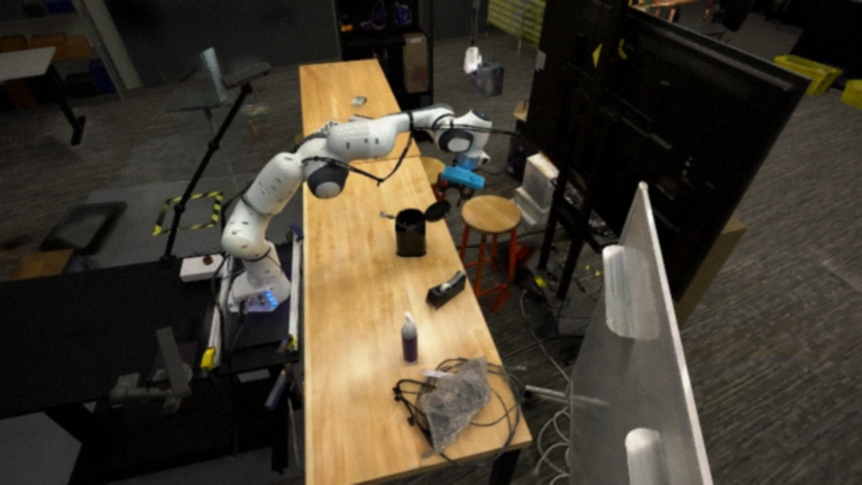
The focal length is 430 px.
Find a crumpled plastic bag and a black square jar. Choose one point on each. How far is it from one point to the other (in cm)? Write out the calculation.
Crumpled plastic bag: pixel (469, 399), depth ≈ 115.3 cm
Black square jar: pixel (409, 227), depth ≈ 157.4 cm
Difference in the image plane ≈ 51.5 cm
Depth difference = 157.4 - 115.3 = 42.1 cm
Distance = sqrt(difference in the image plane^2 + depth difference^2) = sqrt(51.5^2 + 42.1^2) = 66.5 cm
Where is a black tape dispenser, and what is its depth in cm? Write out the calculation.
Location: (449, 289)
Opposite edges: (427, 303), (465, 275)
Size in pixels = sqrt((465 - 427)^2 + (303 - 275)^2) = 47 px
True size ≈ 16.7 cm
Depth = focal length * true size / size in pixels = 430 * 16.7 / 47 = 152.8 cm
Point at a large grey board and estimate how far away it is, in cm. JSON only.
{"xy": [619, 419], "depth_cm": 119.2}
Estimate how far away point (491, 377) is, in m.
1.274
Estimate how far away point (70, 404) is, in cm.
126.7
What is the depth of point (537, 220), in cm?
314.4
